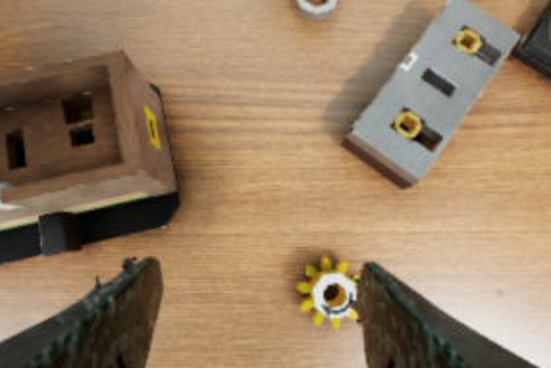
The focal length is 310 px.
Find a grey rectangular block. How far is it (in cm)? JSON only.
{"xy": [413, 89], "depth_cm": 18.4}
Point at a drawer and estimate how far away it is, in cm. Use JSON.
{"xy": [66, 236], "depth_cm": 17.4}
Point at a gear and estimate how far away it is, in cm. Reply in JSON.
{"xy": [347, 295], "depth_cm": 16.8}
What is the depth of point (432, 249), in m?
0.20
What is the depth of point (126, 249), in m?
0.19
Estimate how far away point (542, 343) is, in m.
0.19
